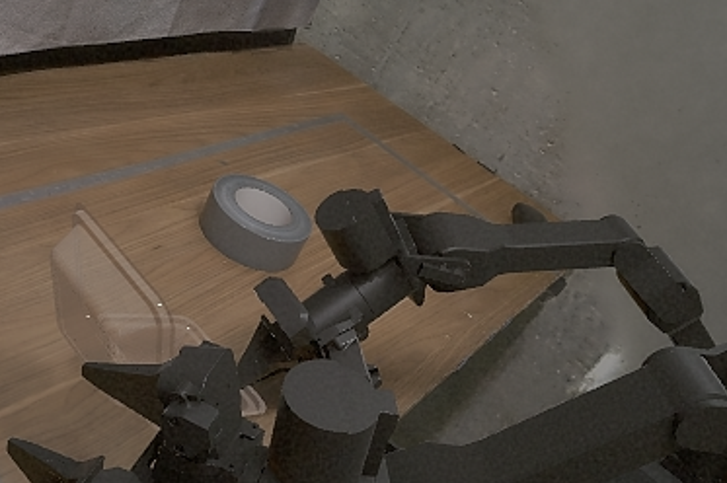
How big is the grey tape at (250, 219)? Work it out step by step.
Actual size ≈ 13.6 cm
Edges: (206, 199), (302, 247)
Size in pixels = √((302 - 206)² + (247 - 199)²) = 107 px
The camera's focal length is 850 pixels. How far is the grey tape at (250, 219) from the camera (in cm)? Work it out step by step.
Depth = focal length · actual size / size in pixels = 850 · 13.6 / 107 = 108.0 cm
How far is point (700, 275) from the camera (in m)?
1.522
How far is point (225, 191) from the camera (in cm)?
109.2
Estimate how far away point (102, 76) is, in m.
1.332
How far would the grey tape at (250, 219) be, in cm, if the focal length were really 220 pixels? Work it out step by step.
Depth = focal length · actual size / size in pixels = 220 · 13.6 / 107 = 28.0 cm
